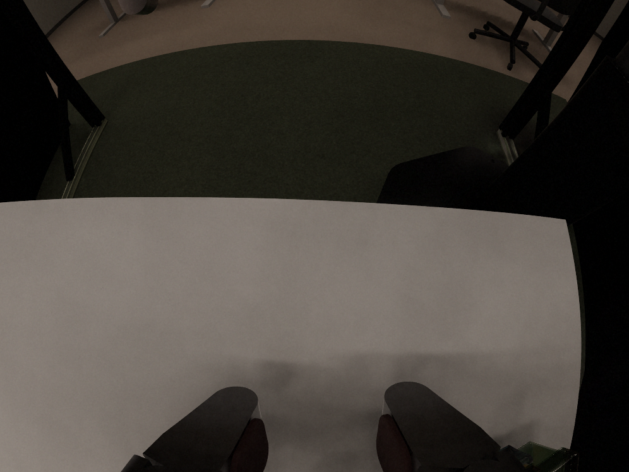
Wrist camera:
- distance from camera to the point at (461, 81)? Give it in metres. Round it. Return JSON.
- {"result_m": 1.18}
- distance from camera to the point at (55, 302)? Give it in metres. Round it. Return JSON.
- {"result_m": 0.14}
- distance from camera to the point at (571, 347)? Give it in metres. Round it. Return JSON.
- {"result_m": 0.13}
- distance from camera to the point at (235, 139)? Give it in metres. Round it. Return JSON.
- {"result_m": 1.04}
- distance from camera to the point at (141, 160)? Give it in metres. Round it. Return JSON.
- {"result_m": 1.02}
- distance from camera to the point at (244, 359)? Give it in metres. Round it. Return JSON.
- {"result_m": 0.14}
